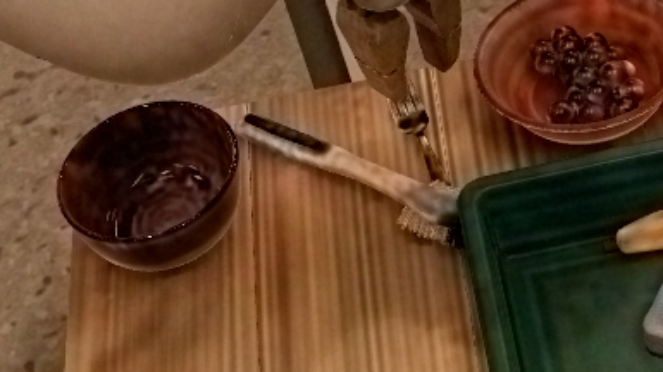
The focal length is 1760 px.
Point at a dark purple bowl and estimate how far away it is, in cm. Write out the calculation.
Position in the image: (131, 174)
Opposite edges: (57, 185), (240, 185)
Apparent size = 240 − 57 = 183 px
Real size ≈ 14.1 cm
Depth = focal length × real size ÷ apparent size = 1760 × 14.1 ÷ 183 = 135.6 cm
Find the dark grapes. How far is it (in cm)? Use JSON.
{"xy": [593, 62], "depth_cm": 130.1}
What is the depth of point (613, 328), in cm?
117.1
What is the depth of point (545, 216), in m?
1.215
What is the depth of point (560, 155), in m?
1.298
